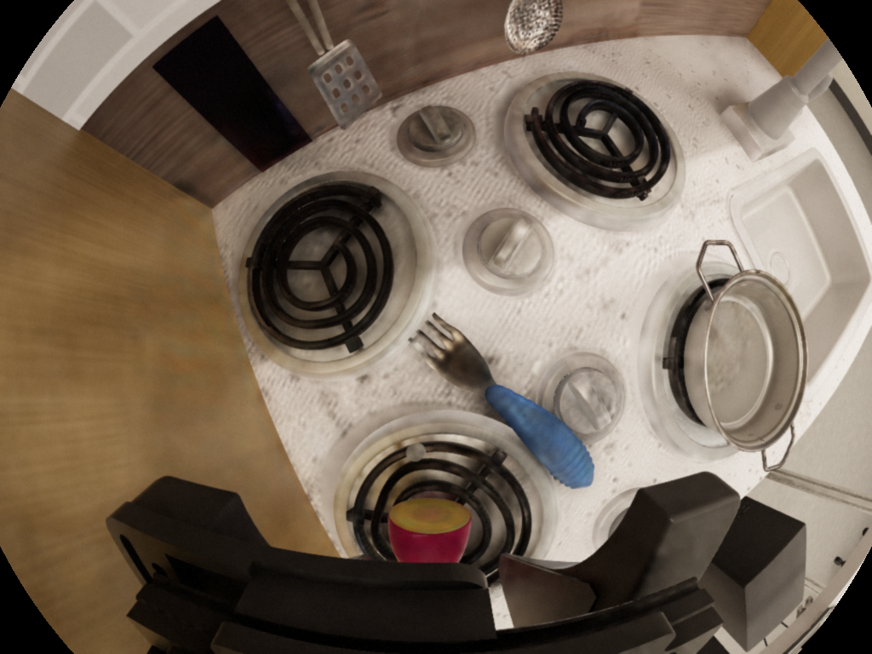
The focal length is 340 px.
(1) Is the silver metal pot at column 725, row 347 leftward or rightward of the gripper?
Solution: Should be right.
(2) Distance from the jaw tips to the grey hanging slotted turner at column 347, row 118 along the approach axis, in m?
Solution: Approximately 0.057 m.
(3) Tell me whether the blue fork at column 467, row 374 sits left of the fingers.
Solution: nope
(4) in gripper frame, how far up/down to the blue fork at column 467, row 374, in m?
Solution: You'd move 0.073 m up.
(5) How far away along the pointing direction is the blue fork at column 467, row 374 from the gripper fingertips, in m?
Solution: The blue fork at column 467, row 374 is 0.065 m ahead.
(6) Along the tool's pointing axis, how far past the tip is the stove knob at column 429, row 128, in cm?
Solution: 9.9 cm more.
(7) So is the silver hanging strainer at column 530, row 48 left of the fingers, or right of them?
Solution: From what I can see, right.
